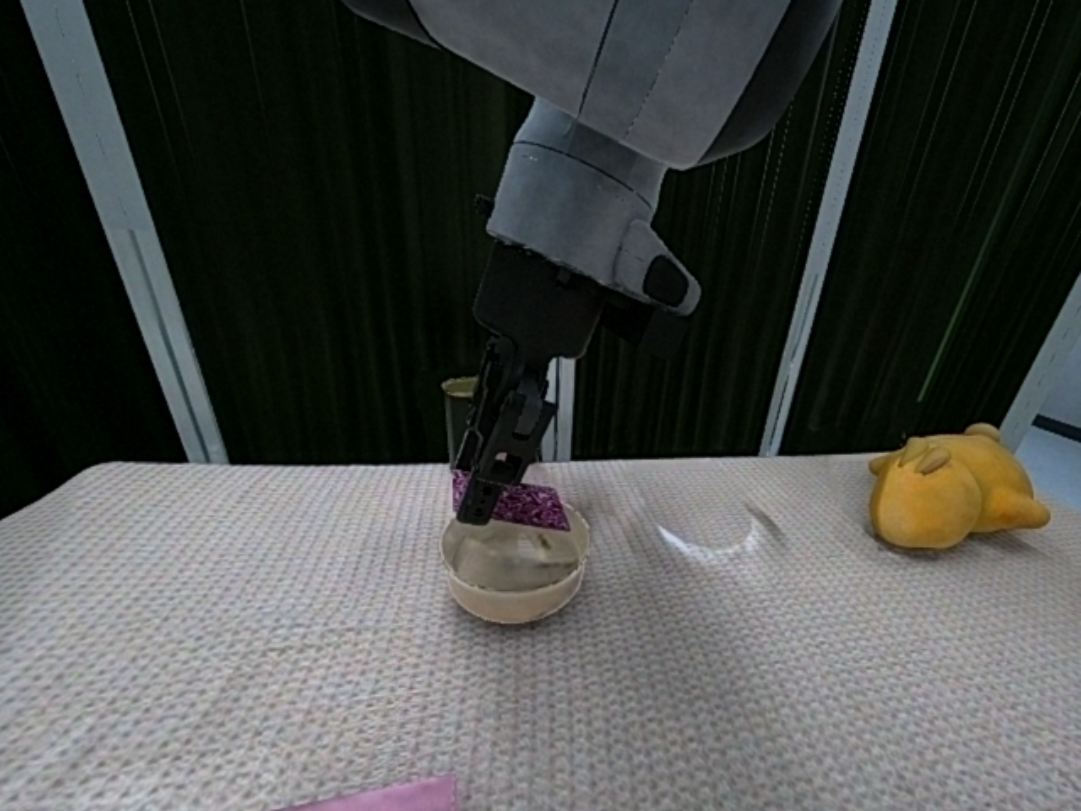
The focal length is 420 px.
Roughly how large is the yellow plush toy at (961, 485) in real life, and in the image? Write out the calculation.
True size ≈ 16.6 cm
Edges: (870, 505), (1026, 472)
Size in pixels = √((1026 − 870)² + (505 − 472)²) = 159 px
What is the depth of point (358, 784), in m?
0.22
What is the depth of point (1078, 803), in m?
0.24
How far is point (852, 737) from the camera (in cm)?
26.4
